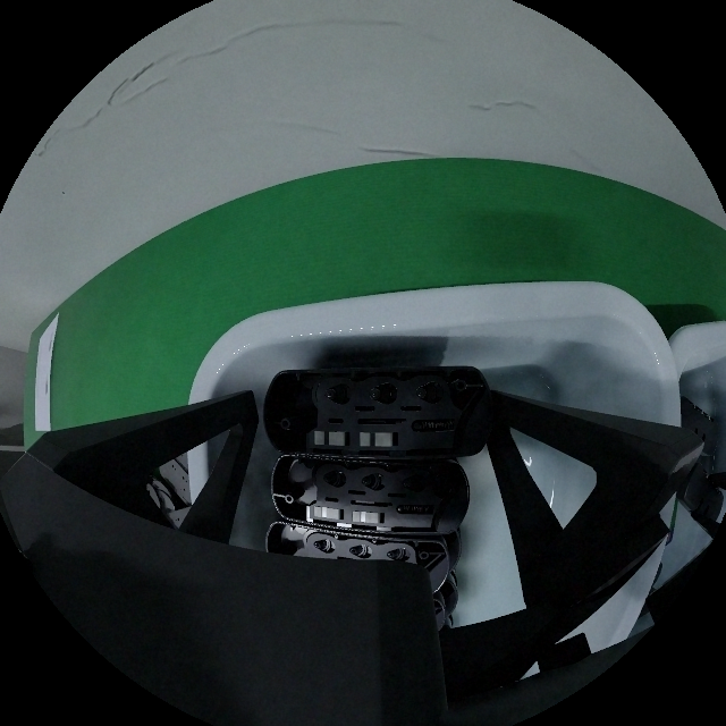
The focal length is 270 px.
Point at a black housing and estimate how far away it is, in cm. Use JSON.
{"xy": [419, 416], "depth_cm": 9.2}
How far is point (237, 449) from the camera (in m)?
0.082
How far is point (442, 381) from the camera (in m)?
0.093
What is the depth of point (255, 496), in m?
0.118
